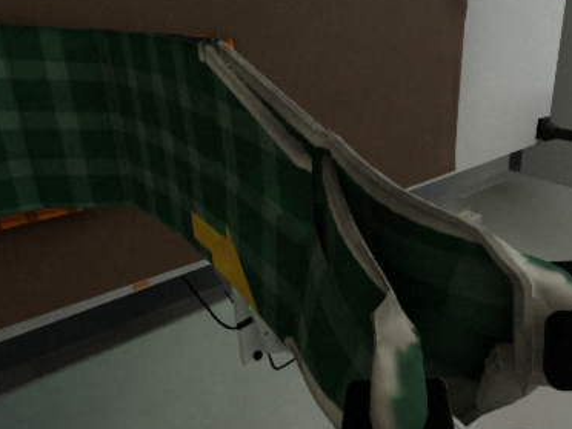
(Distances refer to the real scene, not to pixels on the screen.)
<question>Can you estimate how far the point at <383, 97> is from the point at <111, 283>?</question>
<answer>423 mm</answer>
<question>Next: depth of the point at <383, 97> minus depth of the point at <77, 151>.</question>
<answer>173 mm</answer>
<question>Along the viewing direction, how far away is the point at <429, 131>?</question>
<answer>598 mm</answer>
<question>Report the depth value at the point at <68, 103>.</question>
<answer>331 mm</answer>
